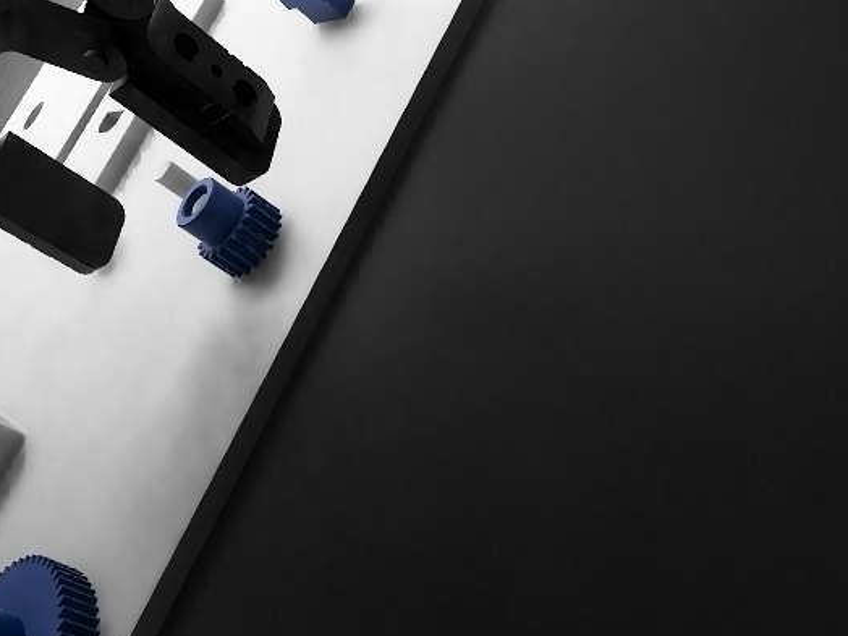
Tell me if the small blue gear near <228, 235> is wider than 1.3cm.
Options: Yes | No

Yes

